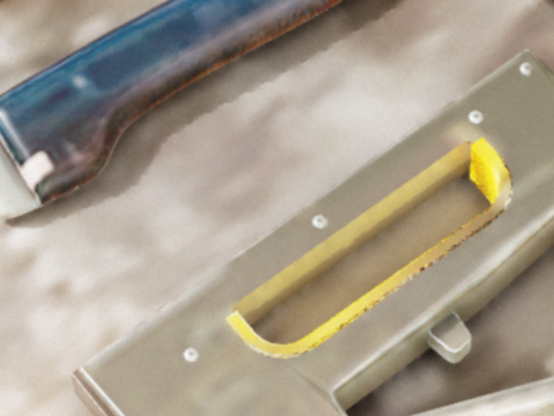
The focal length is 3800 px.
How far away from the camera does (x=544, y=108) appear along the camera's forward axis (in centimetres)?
102.1

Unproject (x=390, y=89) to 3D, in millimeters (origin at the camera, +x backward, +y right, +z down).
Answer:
(-1045, 31, -33)

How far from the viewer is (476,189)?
103.5cm

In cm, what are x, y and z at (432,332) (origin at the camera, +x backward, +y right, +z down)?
(-99.9, 4.1, 3.3)

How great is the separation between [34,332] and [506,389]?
127mm

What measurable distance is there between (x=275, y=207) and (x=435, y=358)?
6.0 cm

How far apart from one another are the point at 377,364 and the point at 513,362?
0.144ft

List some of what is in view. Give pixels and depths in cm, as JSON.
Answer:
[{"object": "blue utility knife", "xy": [4, 164], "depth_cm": 102.1}]

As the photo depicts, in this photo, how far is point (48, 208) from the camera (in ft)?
3.37

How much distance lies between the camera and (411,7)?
1.05m

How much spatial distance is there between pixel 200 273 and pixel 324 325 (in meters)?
0.05

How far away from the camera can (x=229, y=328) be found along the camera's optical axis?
99.4 centimetres

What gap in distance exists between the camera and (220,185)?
103.2 cm

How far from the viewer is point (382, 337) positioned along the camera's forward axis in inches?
39.06

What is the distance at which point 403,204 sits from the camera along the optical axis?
3.355ft
